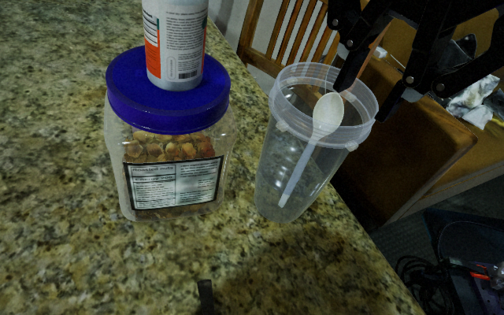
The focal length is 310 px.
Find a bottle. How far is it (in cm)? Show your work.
Position in the image: (171, 57)
Edge pixels: (144, 45), (205, 45)
Apparent span = 205 − 144 = 61 px
True span ≈ 4.9 cm
Depth = focal length × true span / apparent span = 310 × 4.9 / 61 = 24.9 cm
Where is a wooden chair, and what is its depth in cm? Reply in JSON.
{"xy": [264, 62], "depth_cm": 115.4}
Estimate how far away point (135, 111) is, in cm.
25.4
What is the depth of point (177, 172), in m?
0.31
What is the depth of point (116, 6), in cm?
70.7
